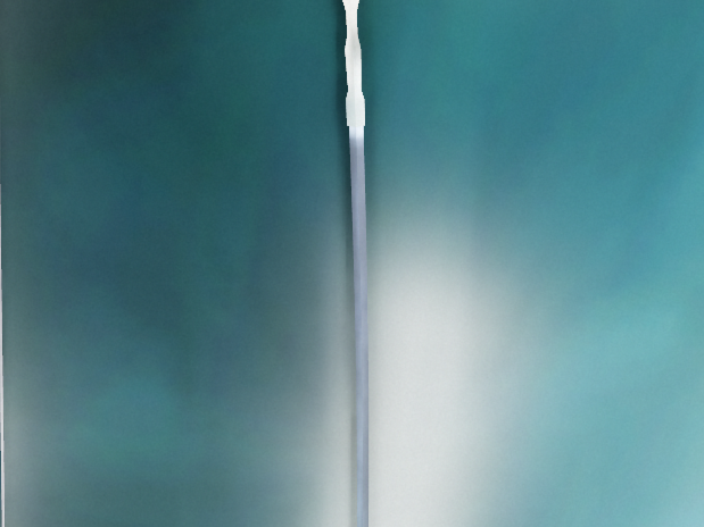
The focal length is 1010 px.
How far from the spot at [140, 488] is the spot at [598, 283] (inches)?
The straight-line distance between the spot at [598, 283] and the spot at [140, 488] is 2.5 in.
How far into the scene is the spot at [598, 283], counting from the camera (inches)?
The spot at [598, 283] sits 4.6 in from the camera.
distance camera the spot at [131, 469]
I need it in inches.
The z-distance from the camera to the spot at [131, 469] is 5.1 in.
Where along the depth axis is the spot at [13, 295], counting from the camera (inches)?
Measured from the camera, the spot at [13, 295] is 4.7 in away.
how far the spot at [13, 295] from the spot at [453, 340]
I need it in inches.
The vector from the spot at [13, 295] to the spot at [453, 340] has a length of 2.0 in.
